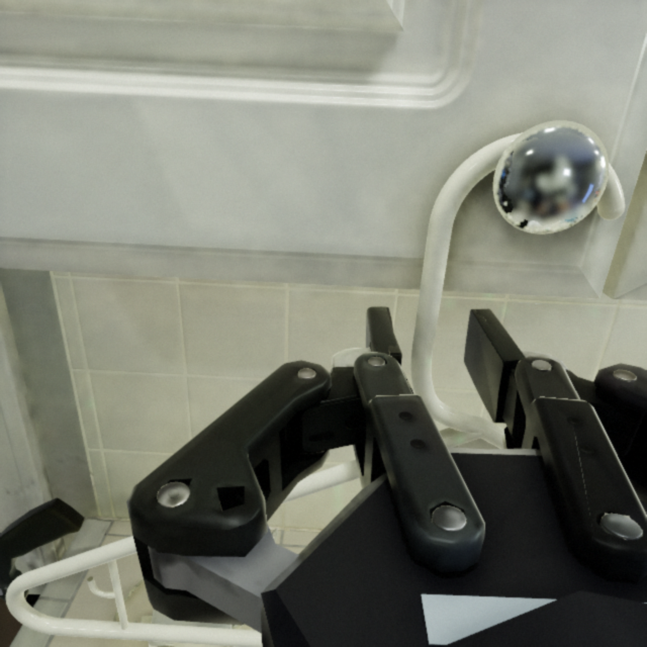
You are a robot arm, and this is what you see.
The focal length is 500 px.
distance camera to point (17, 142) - 15.5 centimetres
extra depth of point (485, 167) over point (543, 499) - 5.6 centimetres
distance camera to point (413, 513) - 7.9 centimetres
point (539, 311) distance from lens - 50.2 centimetres
